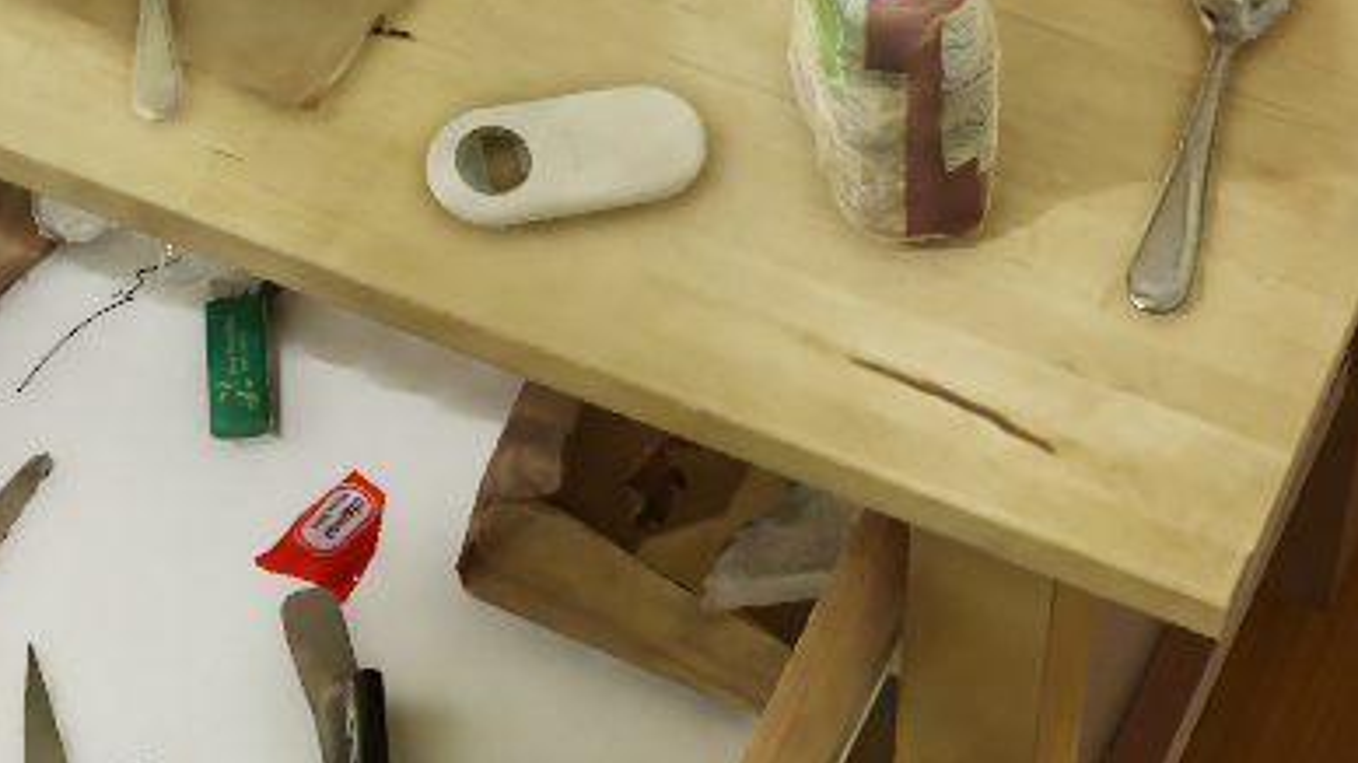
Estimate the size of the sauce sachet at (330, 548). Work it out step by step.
Real size: about 4.8 cm
Edges: (301, 578), (384, 495)
Size in the image = sqrt((384 - 301)^2 + (578 - 495)^2) = 117 px
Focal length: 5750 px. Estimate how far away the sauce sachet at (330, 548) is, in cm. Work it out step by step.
Depth = focal length * real size / size in the image = 5750 * 4.8 / 117 = 235.9 cm
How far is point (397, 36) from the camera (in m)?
2.160
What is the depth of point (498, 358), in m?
2.096
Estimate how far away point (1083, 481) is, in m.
2.051
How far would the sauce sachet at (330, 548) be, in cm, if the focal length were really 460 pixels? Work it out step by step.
Depth = focal length * real size / size in the image = 460 * 4.8 / 117 = 18.9 cm
